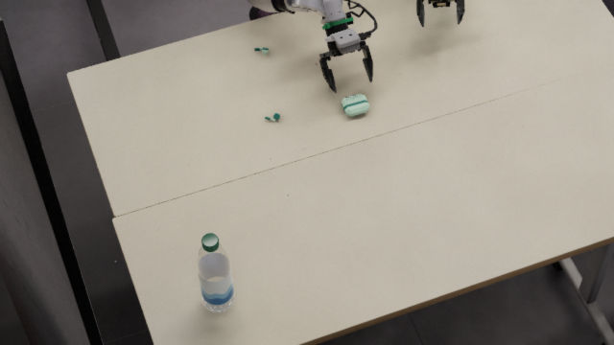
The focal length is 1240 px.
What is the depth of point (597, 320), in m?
3.119
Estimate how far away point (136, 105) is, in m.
2.655
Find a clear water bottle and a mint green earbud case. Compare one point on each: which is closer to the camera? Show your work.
Clear water bottle: pixel (216, 285), depth ≈ 227.3 cm
Mint green earbud case: pixel (358, 103), depth ≈ 262.7 cm
Compare the depths: 227.3 < 262.7
Closer to the camera: clear water bottle
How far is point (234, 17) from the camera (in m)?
3.814
